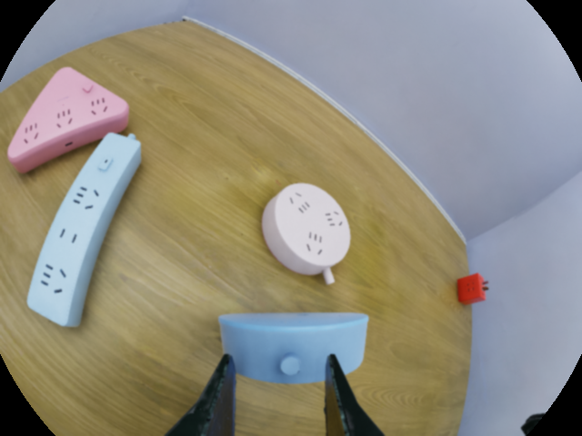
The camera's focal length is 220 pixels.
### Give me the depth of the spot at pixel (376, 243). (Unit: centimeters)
31.7cm

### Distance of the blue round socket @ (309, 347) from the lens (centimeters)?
9.6cm

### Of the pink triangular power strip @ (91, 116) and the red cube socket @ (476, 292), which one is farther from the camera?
The red cube socket

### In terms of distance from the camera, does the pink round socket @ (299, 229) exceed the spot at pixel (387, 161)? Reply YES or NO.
NO

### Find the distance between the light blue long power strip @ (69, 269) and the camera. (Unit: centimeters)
9.7cm

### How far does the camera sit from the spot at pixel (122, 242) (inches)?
6.0in

